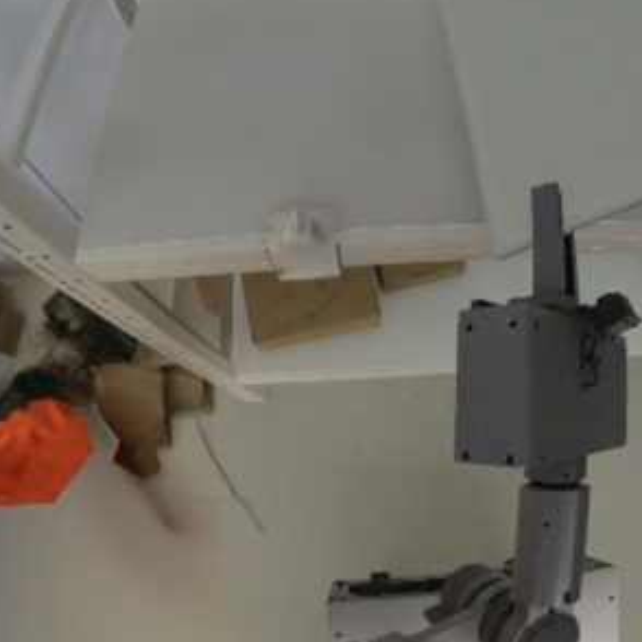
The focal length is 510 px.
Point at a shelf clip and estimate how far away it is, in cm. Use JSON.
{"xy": [293, 252], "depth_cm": 39.3}
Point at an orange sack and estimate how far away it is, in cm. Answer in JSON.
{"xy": [22, 442], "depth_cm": 96.4}
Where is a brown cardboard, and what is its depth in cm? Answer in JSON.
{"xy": [136, 396], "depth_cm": 121.5}
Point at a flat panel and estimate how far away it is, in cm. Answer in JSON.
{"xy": [597, 22], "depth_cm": 31.5}
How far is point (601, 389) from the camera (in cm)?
30.7
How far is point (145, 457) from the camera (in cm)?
119.5
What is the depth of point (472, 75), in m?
0.40
